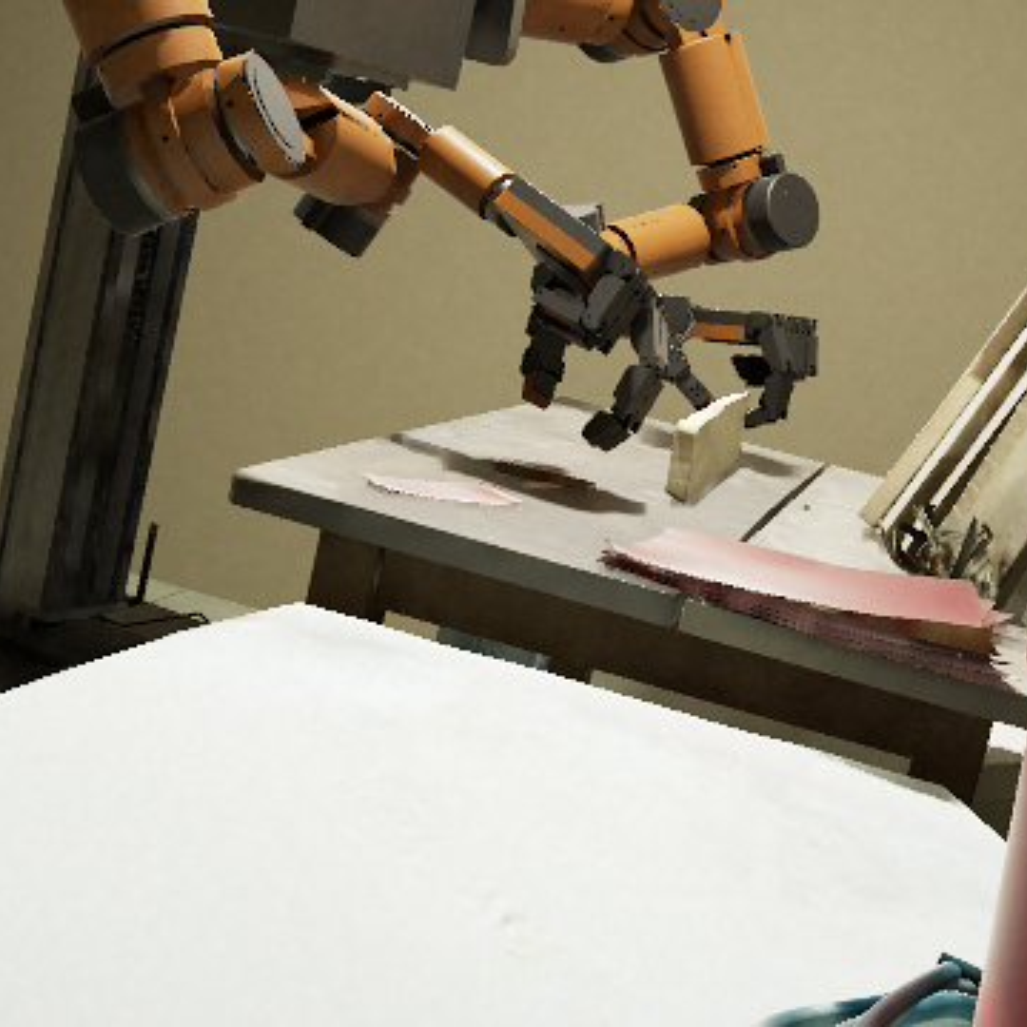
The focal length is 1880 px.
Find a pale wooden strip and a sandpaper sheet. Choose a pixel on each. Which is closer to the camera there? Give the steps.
Pale wooden strip: at (700, 466), depth ≈ 182.3 cm
Sandpaper sheet: at (922, 603), depth ≈ 144.8 cm
Compare the depths: 144.8 < 182.3
Closer: sandpaper sheet
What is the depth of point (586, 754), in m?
1.150
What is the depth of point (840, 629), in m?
1.288
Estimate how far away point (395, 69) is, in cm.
203.9
